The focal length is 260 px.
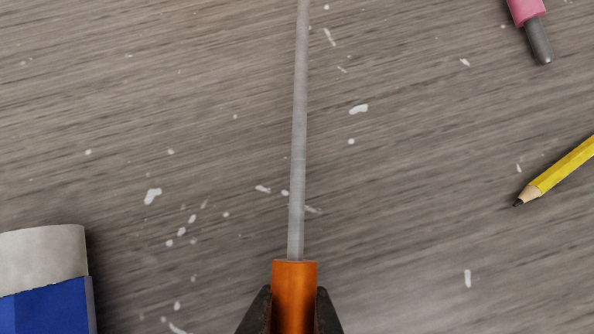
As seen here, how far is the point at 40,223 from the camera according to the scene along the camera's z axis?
0.482 feet

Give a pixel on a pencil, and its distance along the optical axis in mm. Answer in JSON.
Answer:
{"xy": [550, 175], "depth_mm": 146}

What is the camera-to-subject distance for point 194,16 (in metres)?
0.18

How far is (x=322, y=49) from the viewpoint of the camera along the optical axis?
17.4 centimetres

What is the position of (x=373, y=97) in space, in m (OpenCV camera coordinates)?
(0.050, -0.046, 0.166)

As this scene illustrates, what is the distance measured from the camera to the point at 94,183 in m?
0.15

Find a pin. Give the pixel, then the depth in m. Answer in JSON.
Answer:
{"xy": [518, 9], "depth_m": 0.170}

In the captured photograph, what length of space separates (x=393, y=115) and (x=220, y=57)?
12.1cm

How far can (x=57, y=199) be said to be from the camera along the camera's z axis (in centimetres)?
15.0

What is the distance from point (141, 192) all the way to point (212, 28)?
0.392 ft

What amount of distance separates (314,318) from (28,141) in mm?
199

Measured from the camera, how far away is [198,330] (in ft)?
0.44

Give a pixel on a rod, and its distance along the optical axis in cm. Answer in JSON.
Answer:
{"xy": [287, 280], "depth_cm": 8.4}

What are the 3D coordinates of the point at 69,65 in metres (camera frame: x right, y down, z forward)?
(-0.152, -0.068, 0.170)

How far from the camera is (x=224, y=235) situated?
0.15 m

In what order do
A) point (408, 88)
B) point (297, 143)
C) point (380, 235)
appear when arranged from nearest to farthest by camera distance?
point (297, 143) < point (380, 235) < point (408, 88)

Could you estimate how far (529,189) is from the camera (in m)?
0.15

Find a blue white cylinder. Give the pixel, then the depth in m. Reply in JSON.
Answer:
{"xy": [63, 250], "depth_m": 0.119}

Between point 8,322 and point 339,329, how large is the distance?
0.13m

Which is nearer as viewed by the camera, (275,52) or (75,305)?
(75,305)

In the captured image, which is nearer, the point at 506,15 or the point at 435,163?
the point at 435,163
